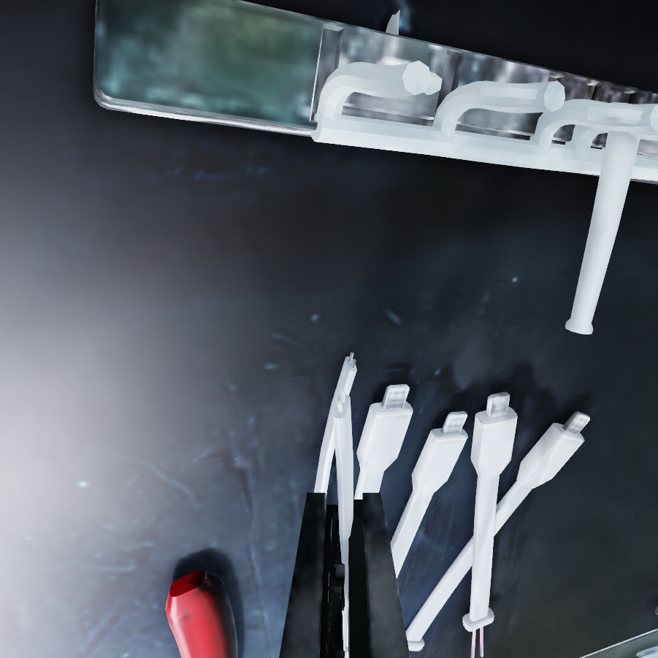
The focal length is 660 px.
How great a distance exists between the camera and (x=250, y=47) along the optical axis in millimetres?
100

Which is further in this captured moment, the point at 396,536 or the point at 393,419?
the point at 396,536

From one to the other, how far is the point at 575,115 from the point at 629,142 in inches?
0.44

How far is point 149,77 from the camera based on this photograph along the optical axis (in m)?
0.096

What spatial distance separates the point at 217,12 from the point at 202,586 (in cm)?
13.4

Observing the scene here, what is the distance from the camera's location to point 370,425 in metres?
0.164

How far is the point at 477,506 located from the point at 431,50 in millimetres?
136

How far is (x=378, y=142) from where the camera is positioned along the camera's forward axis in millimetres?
111

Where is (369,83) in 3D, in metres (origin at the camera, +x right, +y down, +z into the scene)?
(0.006, -0.035, 0.092)

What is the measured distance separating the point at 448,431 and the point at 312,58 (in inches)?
4.16

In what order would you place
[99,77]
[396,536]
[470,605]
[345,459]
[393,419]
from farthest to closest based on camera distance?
[470,605] → [396,536] → [393,419] → [345,459] → [99,77]

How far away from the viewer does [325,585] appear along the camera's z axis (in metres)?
0.114

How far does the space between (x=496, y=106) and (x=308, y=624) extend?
0.284ft

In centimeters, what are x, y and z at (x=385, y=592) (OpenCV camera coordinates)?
(0.9, 4.4, 11.1)

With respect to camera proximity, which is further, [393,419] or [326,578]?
[393,419]

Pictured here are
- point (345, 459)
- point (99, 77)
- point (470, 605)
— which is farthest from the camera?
point (470, 605)

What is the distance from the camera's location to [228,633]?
0.594 feet

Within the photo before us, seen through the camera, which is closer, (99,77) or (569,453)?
(99,77)

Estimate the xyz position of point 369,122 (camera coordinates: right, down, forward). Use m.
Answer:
(0.007, -0.035, 0.110)

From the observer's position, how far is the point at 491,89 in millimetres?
95

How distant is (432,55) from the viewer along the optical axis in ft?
0.365

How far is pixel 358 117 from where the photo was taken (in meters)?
0.110
